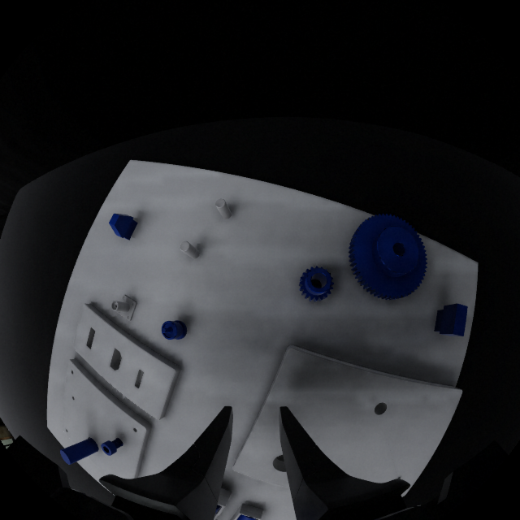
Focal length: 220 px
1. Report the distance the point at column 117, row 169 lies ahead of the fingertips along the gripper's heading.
The point at column 117, row 169 is 14.6 cm ahead.
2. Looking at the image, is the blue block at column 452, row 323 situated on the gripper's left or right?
right
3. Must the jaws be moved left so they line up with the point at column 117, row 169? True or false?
true
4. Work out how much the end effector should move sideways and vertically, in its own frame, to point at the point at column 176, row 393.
It's 6.0 cm left and 2.0 cm down in the gripper's frame.
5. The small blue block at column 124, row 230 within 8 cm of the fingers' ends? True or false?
false
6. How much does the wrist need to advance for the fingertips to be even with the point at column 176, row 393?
Approx. 3.0 cm.
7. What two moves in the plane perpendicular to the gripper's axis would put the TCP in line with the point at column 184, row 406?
To center the point at column 184, row 406 on the tool axis, the gripper moves 5.4 cm left and 2.9 cm down.
